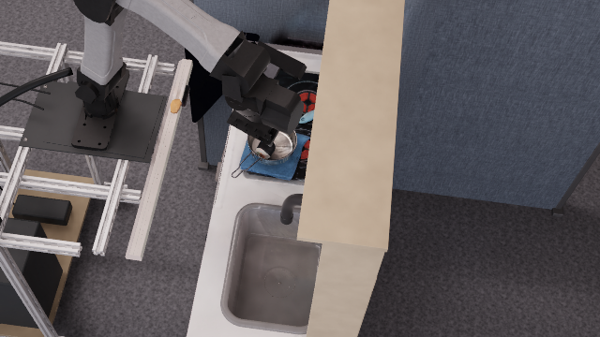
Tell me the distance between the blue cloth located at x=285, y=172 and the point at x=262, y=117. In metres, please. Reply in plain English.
About 0.3 meters, straight-line.
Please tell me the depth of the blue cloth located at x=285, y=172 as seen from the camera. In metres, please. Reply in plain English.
That's 1.5 meters.
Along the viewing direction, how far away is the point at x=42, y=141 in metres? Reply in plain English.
Looks like 1.5 meters.
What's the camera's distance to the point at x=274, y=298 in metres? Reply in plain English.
Estimated at 1.5 meters.
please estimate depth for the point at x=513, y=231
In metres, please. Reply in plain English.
That's 2.2 meters.
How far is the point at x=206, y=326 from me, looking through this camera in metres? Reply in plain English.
Looks like 1.4 meters.
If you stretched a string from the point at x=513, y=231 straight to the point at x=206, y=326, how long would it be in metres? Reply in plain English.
Around 1.2 meters.
